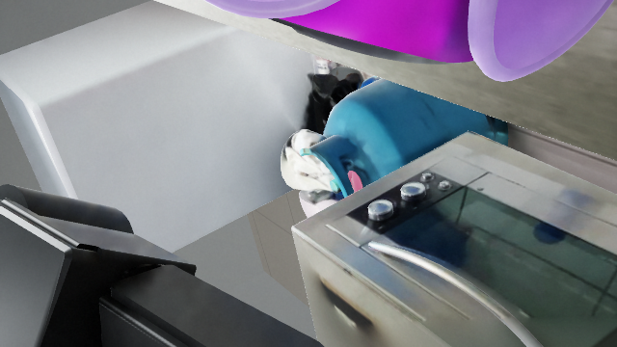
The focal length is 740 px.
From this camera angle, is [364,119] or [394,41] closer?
[394,41]

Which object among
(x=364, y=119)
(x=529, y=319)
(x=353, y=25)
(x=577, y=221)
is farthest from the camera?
(x=364, y=119)

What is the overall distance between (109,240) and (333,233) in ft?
3.367

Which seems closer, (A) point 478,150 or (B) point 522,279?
(B) point 522,279

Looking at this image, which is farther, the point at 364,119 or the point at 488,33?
the point at 364,119

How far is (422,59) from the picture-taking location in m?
0.151

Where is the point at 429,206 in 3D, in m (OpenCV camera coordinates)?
(0.244, 0.067, 1.495)

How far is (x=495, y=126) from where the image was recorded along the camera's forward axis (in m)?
1.867

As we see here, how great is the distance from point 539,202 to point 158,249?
1.093m

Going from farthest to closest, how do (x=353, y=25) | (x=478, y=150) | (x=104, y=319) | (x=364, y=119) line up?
(x=364, y=119)
(x=478, y=150)
(x=104, y=319)
(x=353, y=25)

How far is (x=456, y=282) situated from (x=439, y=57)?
110.3 centimetres

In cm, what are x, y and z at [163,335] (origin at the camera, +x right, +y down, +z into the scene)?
(-7.5, 8.4, 38.5)

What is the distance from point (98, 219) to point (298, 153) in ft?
4.557

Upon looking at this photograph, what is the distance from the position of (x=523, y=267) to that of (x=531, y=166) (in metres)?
0.326

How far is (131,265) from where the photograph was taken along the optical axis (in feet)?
1.455

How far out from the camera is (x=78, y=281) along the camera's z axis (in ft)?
1.381

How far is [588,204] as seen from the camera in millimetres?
1410

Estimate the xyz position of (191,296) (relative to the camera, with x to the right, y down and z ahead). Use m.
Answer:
(-0.065, 0.069, 0.414)

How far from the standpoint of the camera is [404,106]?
5.752 feet

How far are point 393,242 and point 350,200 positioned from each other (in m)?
0.178

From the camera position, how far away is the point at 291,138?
6.437ft

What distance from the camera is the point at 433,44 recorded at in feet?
0.475

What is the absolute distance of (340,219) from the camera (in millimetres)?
1513
